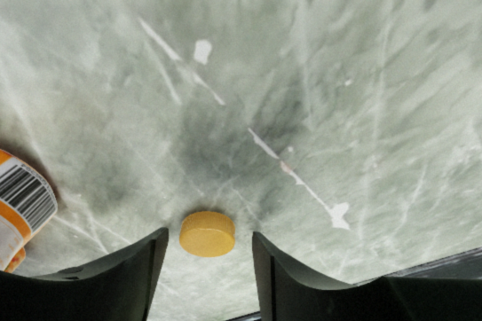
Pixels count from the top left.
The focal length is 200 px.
Looking down the gripper's axis, the fingertips are behind the spot at <355, 278> by 0.6 centimeters.
The lateral offset of the spot at <412, 123> from the gripper fingertips is 9.9 centimeters right.
Measured along the approach axis, the fingertips are short of the spot at <412, 123> by 0.7 centimeters.
The spot at <258, 105> is located 9.1 centimeters from the end effector's fingertips.
